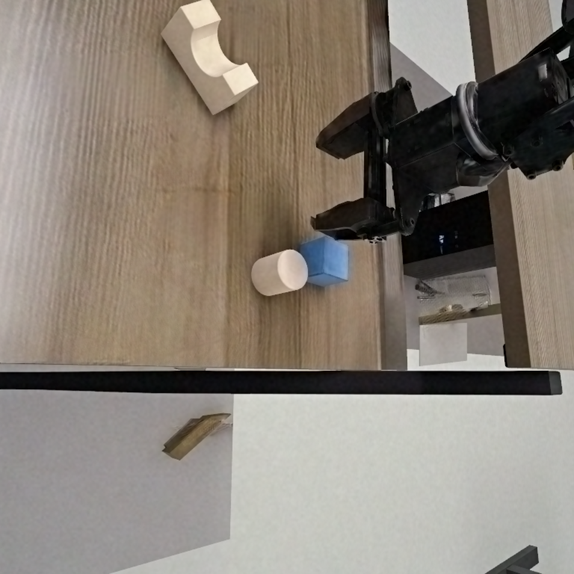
- 3D dist the cream arch at (x=196, y=42) to the surface at (x=209, y=29) (centimeters): 1.4
- depth of the cream arch at (x=196, y=42) (centimeters): 28.9
- the surface at (x=356, y=229) distance from lens (centimeters): 25.7
